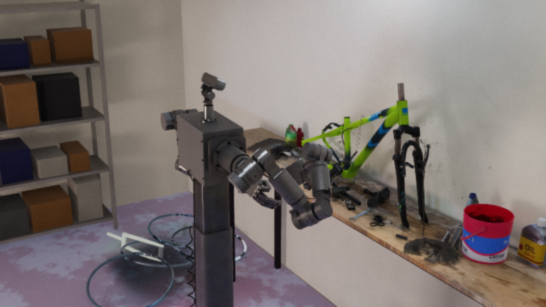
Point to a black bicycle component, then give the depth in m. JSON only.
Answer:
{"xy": [342, 192], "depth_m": 3.234}

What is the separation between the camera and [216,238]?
2.72 metres

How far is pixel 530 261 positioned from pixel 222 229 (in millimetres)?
1284

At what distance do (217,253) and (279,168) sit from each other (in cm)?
62.4

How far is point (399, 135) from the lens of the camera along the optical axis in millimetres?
2906

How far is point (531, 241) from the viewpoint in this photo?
8.452 feet

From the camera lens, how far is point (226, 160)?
2.39 m

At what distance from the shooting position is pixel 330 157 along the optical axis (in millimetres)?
2501

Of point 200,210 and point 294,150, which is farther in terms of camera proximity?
point 294,150

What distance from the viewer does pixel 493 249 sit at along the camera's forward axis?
2.58 meters

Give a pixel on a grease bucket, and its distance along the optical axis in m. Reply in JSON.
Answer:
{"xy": [479, 224], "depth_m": 2.556}

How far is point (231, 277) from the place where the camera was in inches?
110.83

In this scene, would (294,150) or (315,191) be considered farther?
(294,150)

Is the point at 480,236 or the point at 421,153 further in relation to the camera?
the point at 421,153

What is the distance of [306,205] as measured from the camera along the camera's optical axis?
94.10 inches

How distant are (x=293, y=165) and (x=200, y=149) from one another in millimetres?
417

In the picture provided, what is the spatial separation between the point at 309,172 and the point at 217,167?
1.373 ft

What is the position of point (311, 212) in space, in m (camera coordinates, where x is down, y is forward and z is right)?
(0.221, 2.360, 0.145)

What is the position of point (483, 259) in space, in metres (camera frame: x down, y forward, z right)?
(0.436, 2.597, 0.865)
